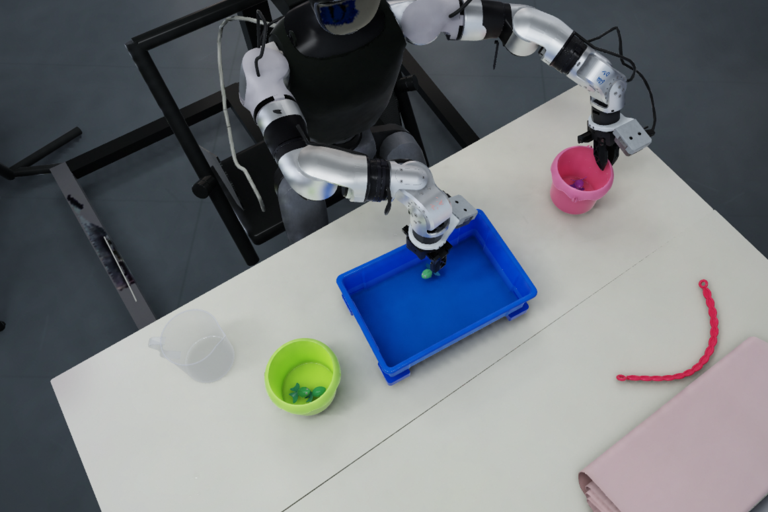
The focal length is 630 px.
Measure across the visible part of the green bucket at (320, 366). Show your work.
Real span: about 11.7 cm
Opposite edges: (289, 412), (315, 339)
Apparent span = sqrt((315 - 289)^2 + (412 - 339)^2) = 77 px
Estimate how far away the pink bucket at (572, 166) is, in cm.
117.7
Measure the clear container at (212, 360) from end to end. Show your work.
Real span: about 13.8 cm
Opposite edges: (168, 321), (229, 371)
Apparent span = sqrt((229 - 168)^2 + (371 - 321)^2) = 79 px
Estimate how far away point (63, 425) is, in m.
1.76
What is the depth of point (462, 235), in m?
1.19
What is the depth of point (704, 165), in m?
2.24
